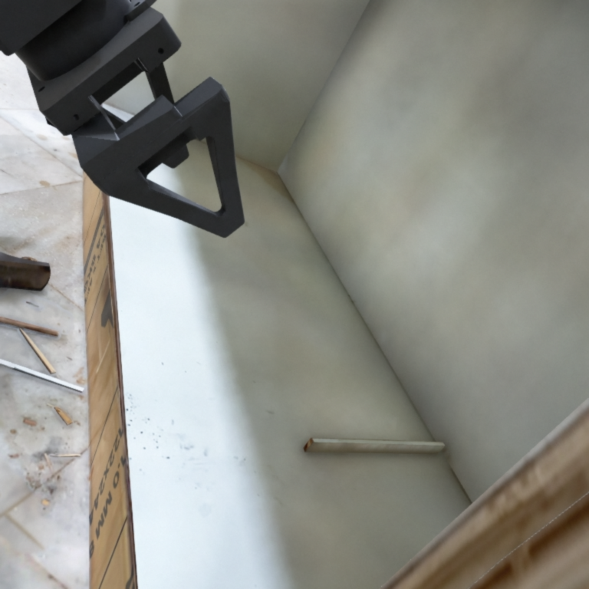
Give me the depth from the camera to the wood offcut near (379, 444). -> about 718mm
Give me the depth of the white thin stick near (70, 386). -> about 698mm
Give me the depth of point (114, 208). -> about 901mm
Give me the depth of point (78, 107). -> about 224mm
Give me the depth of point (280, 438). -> about 662mm
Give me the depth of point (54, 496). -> about 578mm
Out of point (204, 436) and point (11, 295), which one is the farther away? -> point (11, 295)
